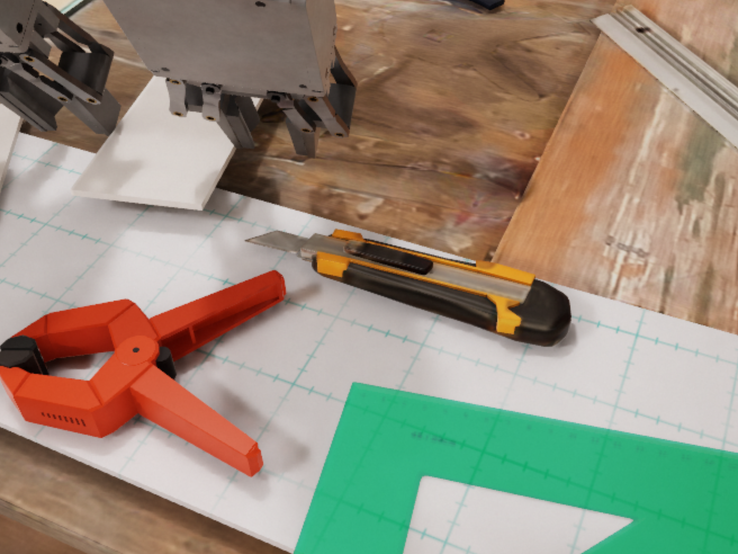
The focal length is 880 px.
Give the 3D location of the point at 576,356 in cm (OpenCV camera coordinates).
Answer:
(10.5, 4.0, 45.2)

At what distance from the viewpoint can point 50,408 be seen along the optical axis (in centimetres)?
41.4

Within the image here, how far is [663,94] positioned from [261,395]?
0.378 metres

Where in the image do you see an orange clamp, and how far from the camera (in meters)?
[181,333], 0.461 meters

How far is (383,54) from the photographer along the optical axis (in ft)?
2.289

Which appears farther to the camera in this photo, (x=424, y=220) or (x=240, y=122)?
(x=424, y=220)

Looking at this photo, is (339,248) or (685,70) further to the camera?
(685,70)

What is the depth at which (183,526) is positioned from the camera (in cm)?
40.4

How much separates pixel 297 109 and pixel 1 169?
0.226m

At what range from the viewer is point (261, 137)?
2.030ft

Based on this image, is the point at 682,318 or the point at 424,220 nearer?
the point at 682,318

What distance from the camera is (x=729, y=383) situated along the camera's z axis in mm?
437

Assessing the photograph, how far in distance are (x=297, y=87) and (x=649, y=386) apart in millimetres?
226

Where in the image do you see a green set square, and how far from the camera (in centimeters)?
(701,529), 37.9 centimeters

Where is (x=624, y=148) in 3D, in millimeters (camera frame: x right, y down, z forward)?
(170, -86, 586)

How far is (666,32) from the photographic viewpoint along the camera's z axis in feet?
2.281

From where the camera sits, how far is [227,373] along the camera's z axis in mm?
449

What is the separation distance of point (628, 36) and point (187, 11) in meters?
0.430

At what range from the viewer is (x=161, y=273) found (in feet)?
1.651
